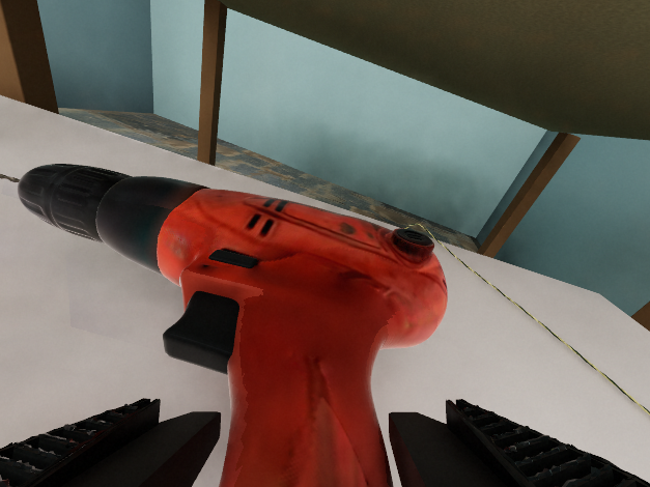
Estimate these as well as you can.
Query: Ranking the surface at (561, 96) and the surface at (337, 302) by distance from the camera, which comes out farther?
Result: The surface at (561, 96).
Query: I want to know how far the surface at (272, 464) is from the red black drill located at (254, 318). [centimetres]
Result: About 4.4 cm.
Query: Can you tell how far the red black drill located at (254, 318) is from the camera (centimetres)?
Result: About 9.0 cm.
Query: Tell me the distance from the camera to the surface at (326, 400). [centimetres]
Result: About 6.6 cm.
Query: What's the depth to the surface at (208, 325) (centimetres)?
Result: About 9.0 cm.
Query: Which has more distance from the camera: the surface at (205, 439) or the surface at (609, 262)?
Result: The surface at (609, 262).
